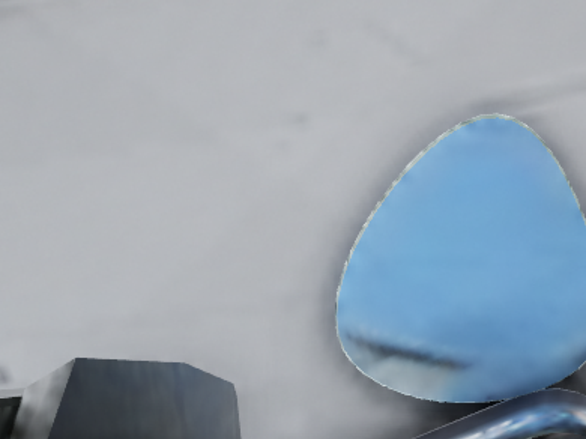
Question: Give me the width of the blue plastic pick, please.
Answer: around 3.0 cm

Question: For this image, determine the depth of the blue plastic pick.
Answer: around 12.6 cm

